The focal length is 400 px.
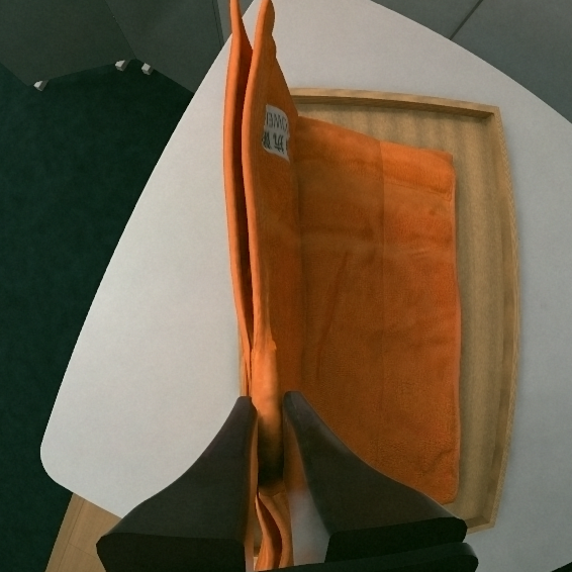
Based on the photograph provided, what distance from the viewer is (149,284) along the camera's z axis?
326 millimetres

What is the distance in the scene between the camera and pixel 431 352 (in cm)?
32.7

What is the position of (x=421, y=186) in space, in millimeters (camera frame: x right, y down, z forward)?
(119, -85, 322)

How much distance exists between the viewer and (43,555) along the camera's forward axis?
1007mm

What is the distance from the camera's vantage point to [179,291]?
1.078 ft

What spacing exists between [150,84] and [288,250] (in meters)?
1.085

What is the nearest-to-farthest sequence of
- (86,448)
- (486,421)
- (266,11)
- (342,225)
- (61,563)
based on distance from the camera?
(266,11) < (342,225) < (86,448) < (486,421) < (61,563)

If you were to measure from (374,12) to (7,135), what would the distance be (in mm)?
1234

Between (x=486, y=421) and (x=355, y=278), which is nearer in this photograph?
(x=355, y=278)

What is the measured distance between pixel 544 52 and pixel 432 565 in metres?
0.625

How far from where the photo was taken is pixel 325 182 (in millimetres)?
294

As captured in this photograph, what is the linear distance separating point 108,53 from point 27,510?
1.542 metres

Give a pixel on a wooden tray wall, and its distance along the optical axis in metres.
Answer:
[507, 241], 0.334 metres

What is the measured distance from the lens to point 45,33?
2.566ft

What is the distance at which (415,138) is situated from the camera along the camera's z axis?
0.339 m

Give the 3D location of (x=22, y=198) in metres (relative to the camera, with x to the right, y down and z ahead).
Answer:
(-0.817, -0.273, 1.019)

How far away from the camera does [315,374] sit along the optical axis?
0.955ft

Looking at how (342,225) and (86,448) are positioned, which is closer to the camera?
(342,225)
